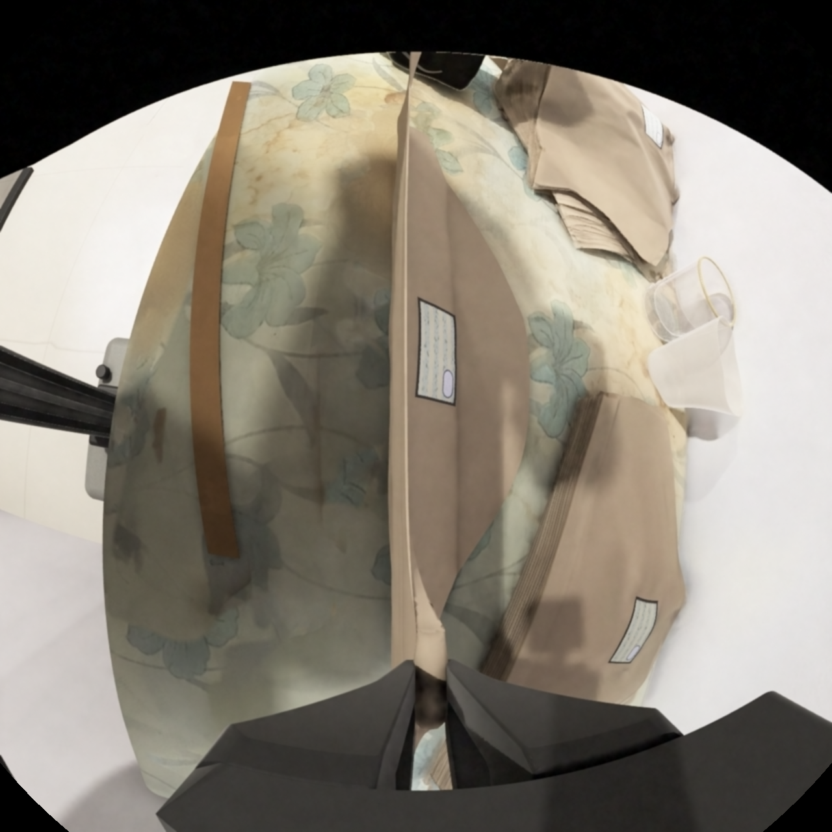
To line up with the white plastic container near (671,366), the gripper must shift right.
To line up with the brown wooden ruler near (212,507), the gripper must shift left.
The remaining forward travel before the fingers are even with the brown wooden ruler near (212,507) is 0.148 meters.
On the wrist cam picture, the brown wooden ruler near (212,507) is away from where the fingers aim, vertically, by 0.028 meters up.
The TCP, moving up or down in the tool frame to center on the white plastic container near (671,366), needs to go 0.164 meters up.
